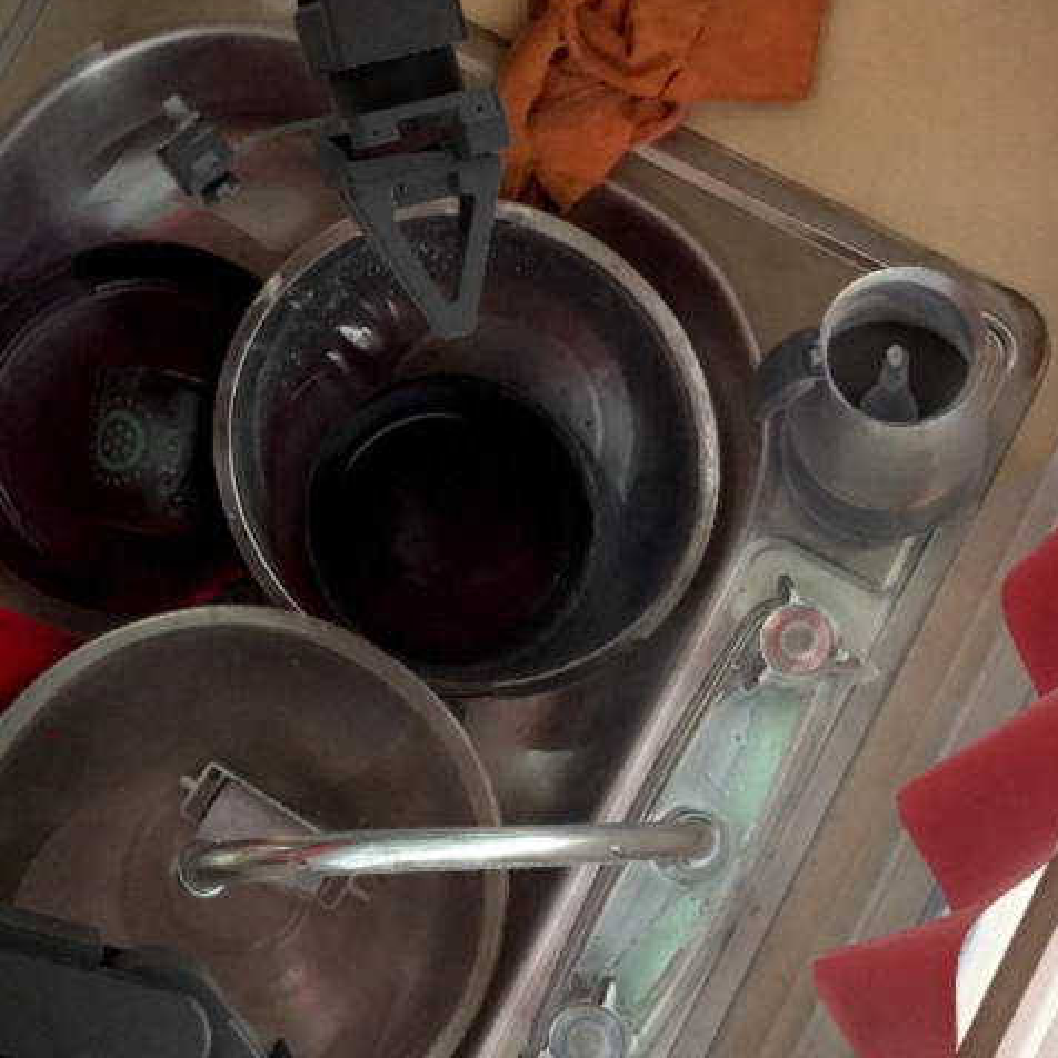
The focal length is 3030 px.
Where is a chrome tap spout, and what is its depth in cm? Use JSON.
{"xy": [416, 845], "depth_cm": 124.7}
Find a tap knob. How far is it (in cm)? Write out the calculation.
Position in the image: (792, 645)
Edges: (748, 690), (826, 617)
Size in the image = sqrt((826 - 748)^2 + (690 - 617)^2) = 107 px
Physical size: about 5.0 cm
Depth = focal length * physical size / size in the image = 3030 * 5.0 / 107 = 141.6 cm
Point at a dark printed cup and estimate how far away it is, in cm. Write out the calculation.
Position in the image: (125, 485)
Edges: (139, 533), (163, 371)
Size in the image = sqrt((163 - 139)^2 + (533 - 371)^2) = 164 px
Physical size: about 8.6 cm
Depth = focal length * physical size / size in the image = 3030 * 8.6 / 164 = 158.9 cm
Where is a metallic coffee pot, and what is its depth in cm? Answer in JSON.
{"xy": [899, 336], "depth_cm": 143.0}
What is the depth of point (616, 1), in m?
1.492
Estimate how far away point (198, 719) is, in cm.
157.0
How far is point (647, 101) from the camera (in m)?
1.500
